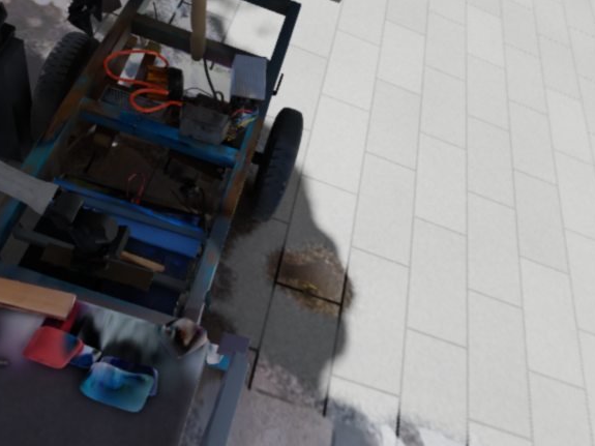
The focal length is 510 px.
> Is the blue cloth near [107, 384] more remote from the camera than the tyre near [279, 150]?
no
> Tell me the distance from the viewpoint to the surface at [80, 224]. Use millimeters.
around 1181mm
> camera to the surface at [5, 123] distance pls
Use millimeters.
around 1827mm
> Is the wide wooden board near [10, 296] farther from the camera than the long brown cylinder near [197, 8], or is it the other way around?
the long brown cylinder
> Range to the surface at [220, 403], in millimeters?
around 1042mm
